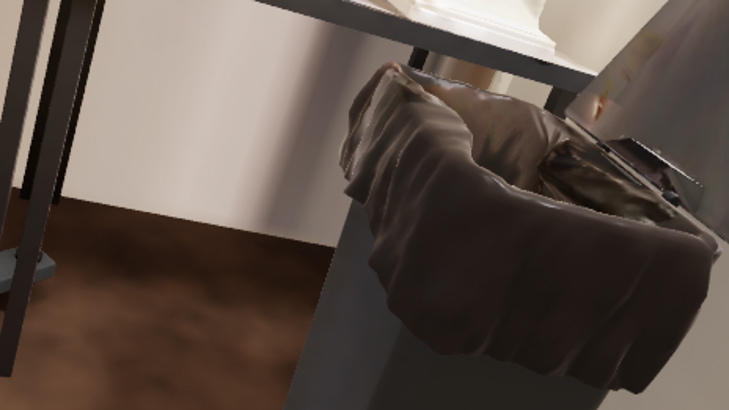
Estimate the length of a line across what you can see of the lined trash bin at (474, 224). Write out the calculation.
Real span ≈ 45.8 cm
Endpoints: (347, 186), (706, 294)
Apparent span = √((706 − 347)² + (294 − 186)²) = 375 px
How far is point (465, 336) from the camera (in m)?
0.759
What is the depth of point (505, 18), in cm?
127.9
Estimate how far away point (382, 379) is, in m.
0.876
